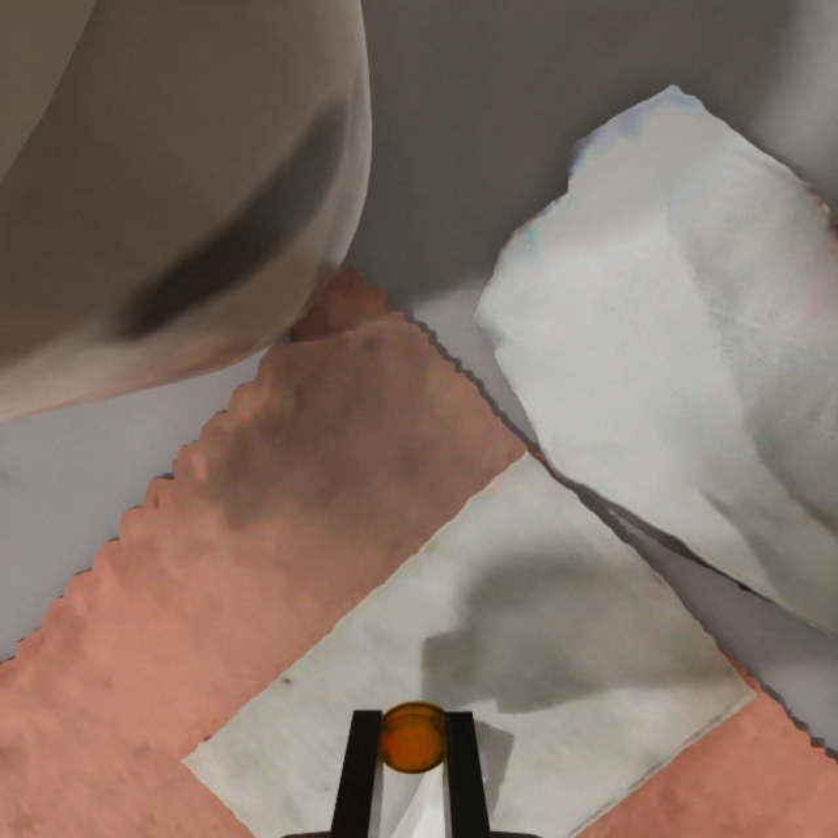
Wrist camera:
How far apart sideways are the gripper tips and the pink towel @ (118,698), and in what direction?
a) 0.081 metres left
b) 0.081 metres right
a
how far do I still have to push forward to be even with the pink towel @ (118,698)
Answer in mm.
23 millimetres
